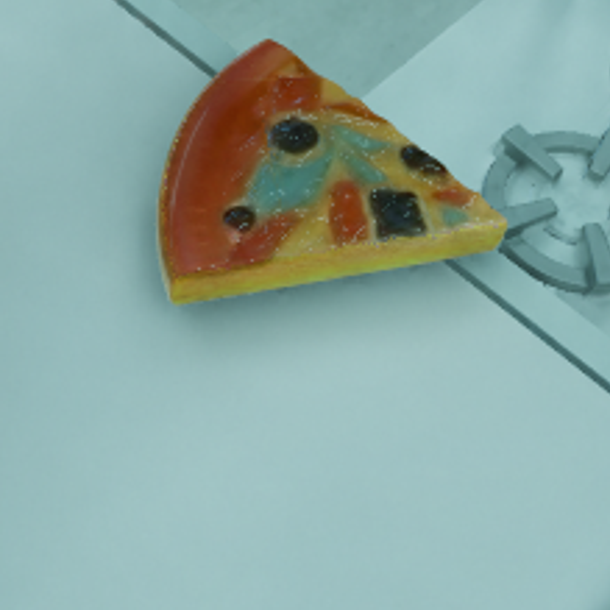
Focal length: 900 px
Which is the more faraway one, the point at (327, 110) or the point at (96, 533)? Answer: The point at (327, 110).
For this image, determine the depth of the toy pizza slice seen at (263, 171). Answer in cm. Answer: 18.1 centimeters.
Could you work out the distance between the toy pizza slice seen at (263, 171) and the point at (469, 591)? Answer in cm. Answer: 8.6 centimeters.
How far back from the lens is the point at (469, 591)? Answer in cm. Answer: 16.4 centimeters.
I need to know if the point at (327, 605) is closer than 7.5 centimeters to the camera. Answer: Nope.
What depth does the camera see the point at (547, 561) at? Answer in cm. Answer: 16.8 centimeters.
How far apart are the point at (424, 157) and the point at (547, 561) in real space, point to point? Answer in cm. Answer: 7.9 centimeters.
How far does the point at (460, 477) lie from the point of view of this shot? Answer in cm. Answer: 17.3 centimeters.
